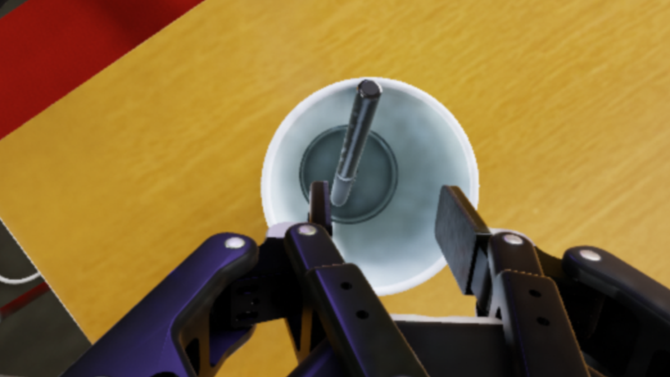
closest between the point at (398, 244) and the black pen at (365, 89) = the black pen at (365, 89)
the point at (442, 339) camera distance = 9.5 cm
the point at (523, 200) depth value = 33.7 cm
